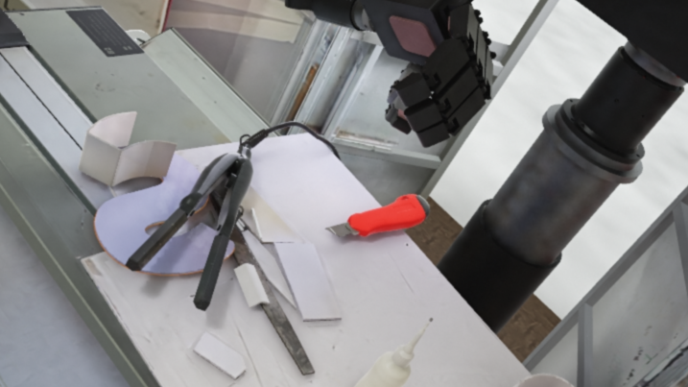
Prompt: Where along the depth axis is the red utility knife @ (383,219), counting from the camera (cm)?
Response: approx. 95 cm

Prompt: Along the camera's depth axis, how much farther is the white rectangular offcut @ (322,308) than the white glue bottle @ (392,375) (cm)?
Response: approx. 11 cm

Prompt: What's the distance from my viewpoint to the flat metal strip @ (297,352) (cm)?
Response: approx. 75 cm

